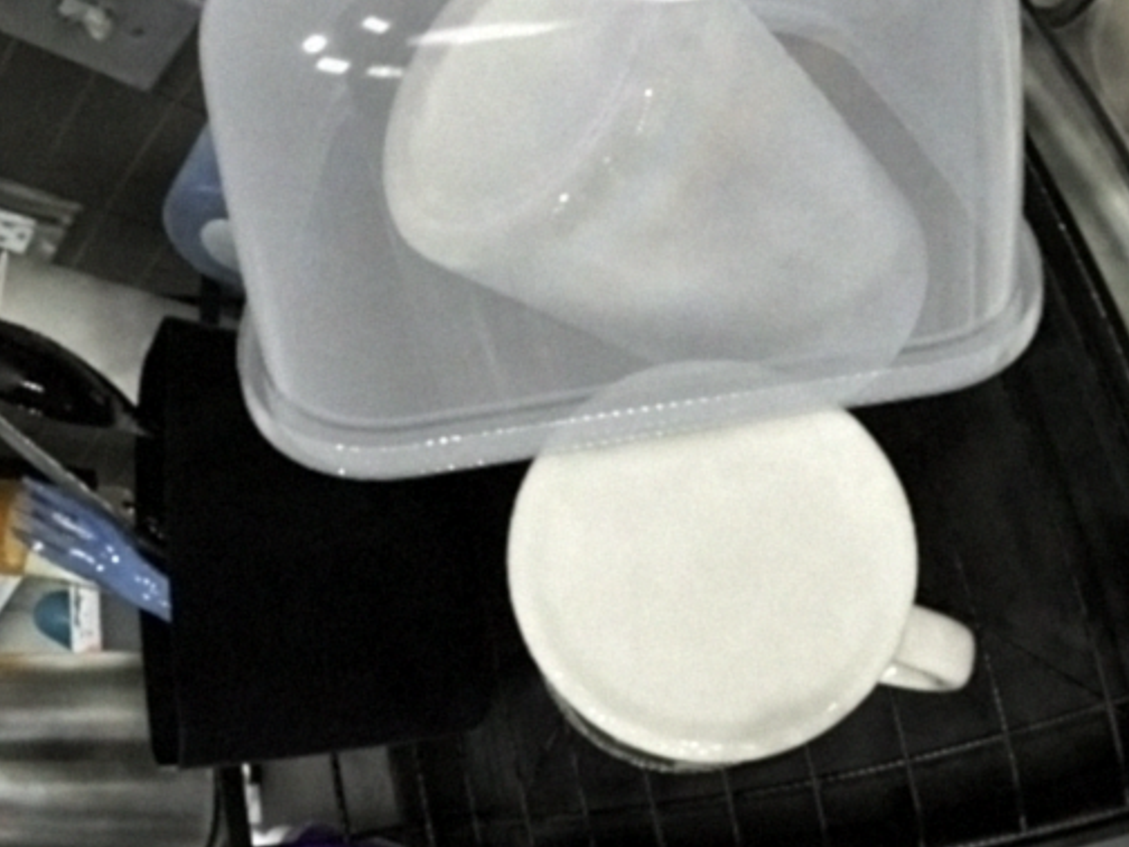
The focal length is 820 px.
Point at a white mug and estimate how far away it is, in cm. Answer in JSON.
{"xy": [789, 525], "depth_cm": 14.1}
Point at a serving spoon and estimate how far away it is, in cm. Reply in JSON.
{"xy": [32, 370], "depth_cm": 23.4}
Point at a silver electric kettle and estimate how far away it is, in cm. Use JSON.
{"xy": [90, 796], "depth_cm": 37.5}
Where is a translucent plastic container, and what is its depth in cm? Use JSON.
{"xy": [641, 12], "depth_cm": 9.7}
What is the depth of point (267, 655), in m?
0.223
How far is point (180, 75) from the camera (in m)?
0.347
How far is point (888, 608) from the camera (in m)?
0.134
